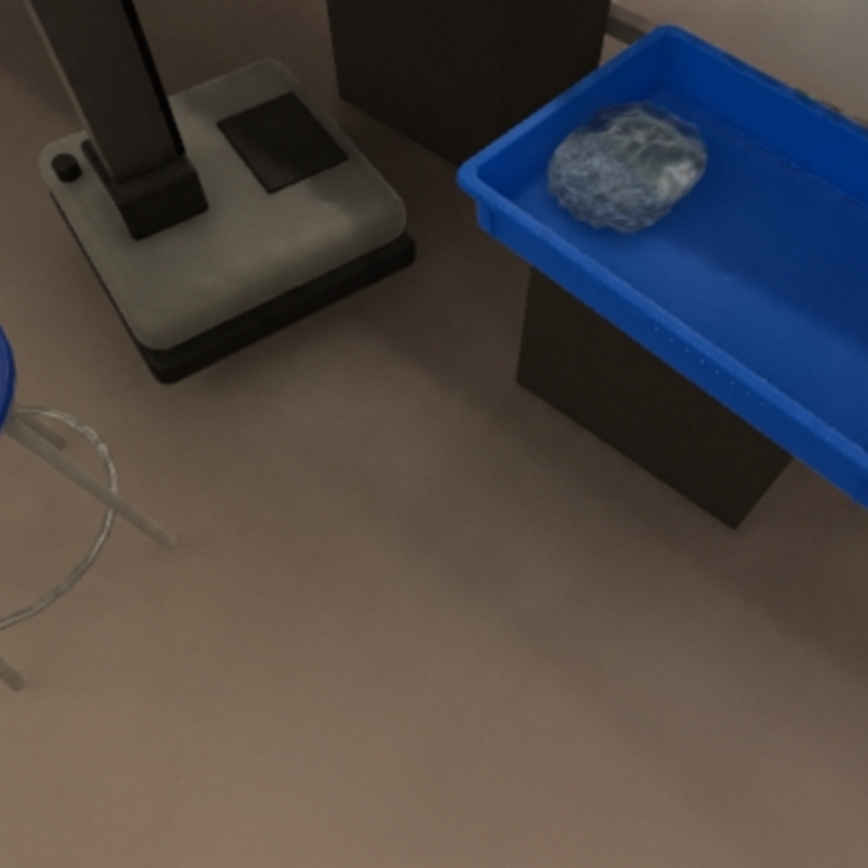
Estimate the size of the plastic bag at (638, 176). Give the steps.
Actual size: about 14.6 cm
Edge pixels: (588, 121), (668, 210)
Size in the image = sqrt((668 - 588)^2 + (210 - 121)^2) = 120 px
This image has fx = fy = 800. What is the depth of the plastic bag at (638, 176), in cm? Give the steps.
Depth = focal length * actual size / size in the image = 800 * 14.6 / 120 = 97.3 cm
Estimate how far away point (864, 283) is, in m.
0.88
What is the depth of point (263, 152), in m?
1.32
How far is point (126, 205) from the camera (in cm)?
116.7
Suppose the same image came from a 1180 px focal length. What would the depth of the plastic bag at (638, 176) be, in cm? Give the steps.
Depth = focal length * actual size / size in the image = 1180 * 14.6 / 120 = 143.6 cm
